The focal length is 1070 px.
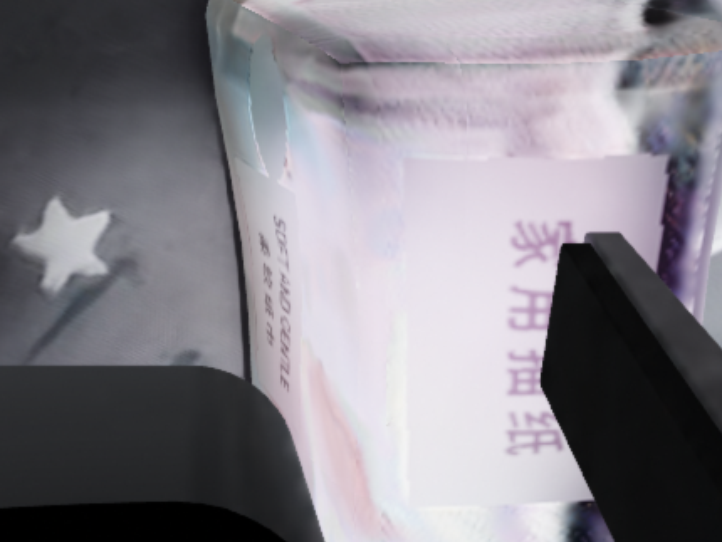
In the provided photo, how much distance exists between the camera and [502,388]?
210mm

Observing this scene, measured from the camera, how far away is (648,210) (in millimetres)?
196

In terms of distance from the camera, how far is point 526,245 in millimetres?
198

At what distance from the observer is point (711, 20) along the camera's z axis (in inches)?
7.51

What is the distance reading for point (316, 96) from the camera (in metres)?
0.192

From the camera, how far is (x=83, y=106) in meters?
0.234

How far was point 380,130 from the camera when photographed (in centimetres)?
18.9

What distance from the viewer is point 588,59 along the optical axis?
0.608ft
